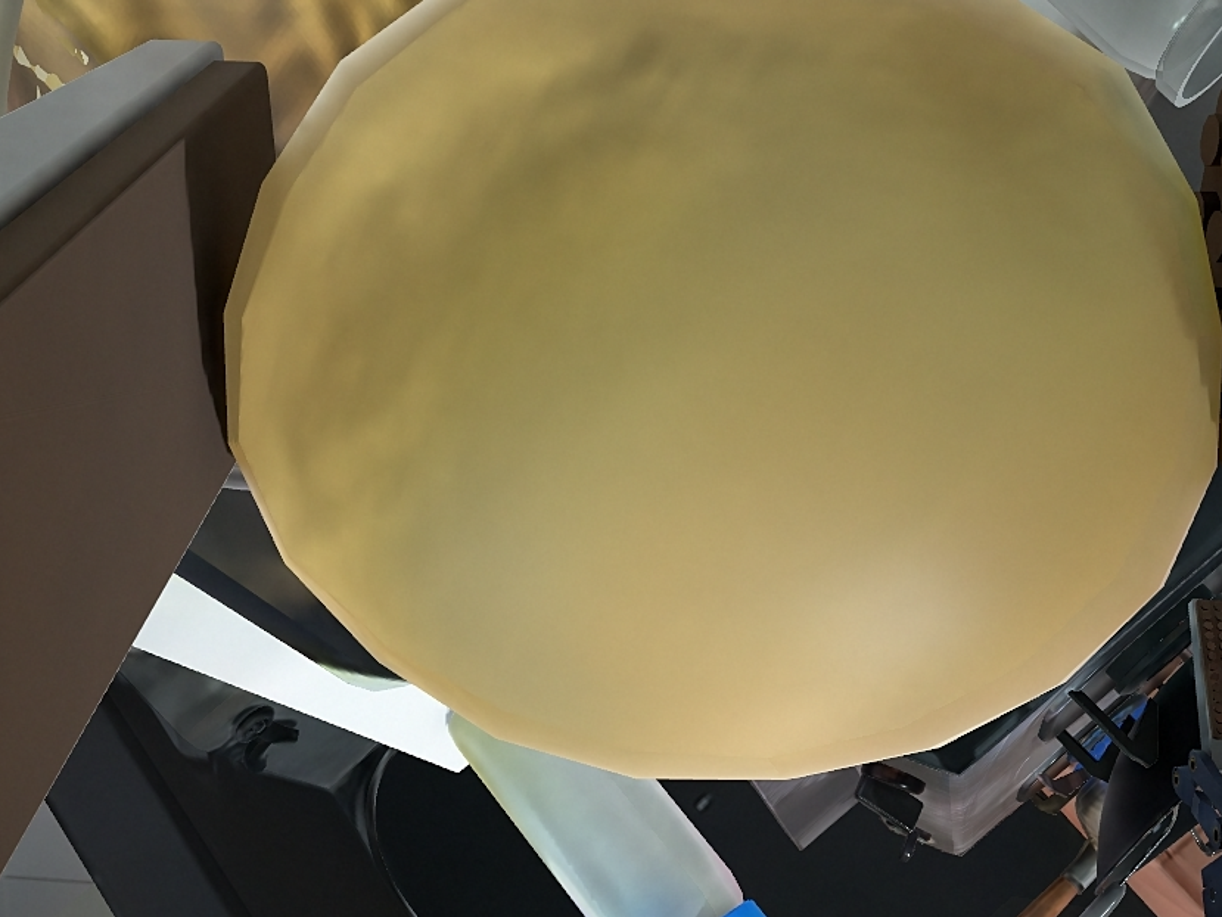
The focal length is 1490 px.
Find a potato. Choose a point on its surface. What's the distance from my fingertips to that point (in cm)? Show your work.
Where the fingertips would meet: at (727, 204), depth ≈ 10.0 cm
Potato: at (531, 370), depth ≈ 6.8 cm
Ahead = object depth − fingertip depth = 6.8 − 10.0 = -3.2 cm
Right of the fingertips ≈ -1.0 cm
Down from the fingertips ≈ 1.3 cm
Distance = √(ahead² + right² + down²) = √((-3.2)² + (-1.0)² + 1.3²) = 3.6 cm
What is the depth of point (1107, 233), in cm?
7.2
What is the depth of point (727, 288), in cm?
6.7
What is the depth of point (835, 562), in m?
0.072
